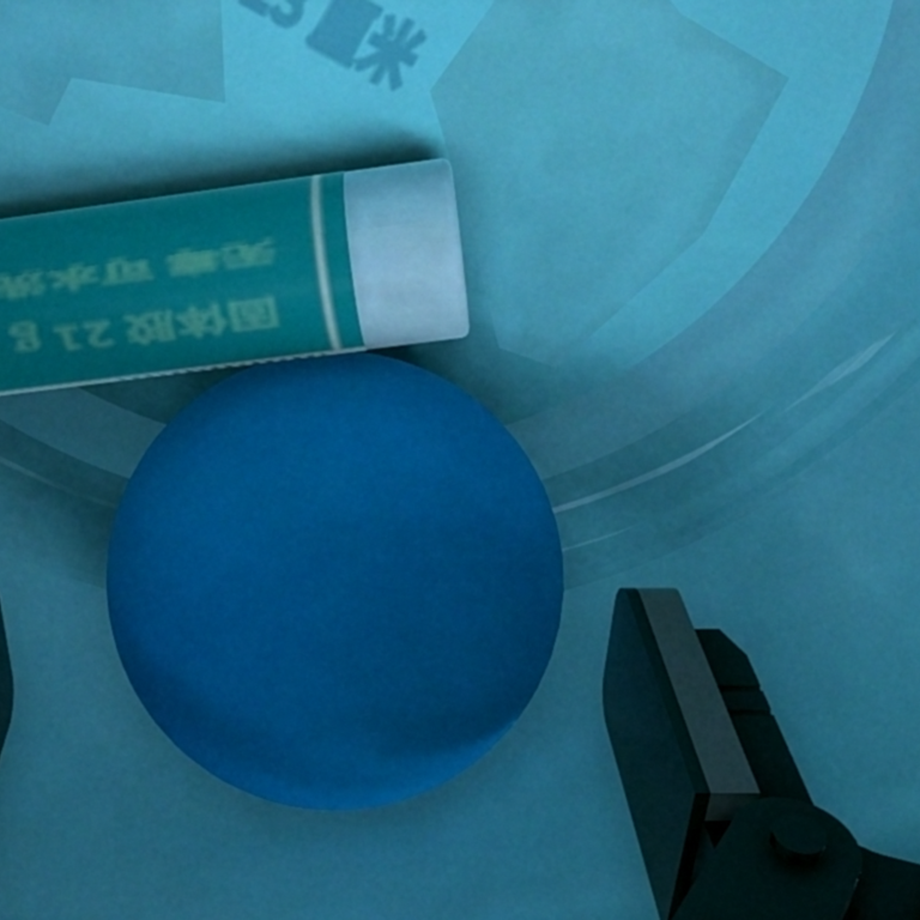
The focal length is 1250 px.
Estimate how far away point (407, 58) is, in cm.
15.8
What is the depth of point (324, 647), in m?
0.14
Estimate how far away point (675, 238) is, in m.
0.17
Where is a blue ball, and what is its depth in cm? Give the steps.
Pixel: (350, 494)
Edges: (107, 610), (563, 555)
Span in pixels = sqrt((563 - 107)^2 + (610 - 555)^2) = 459 px
True span: about 5.8 cm
Distance = focal length * true span / span in pixels = 1250 * 5.8 / 459 = 15.8 cm
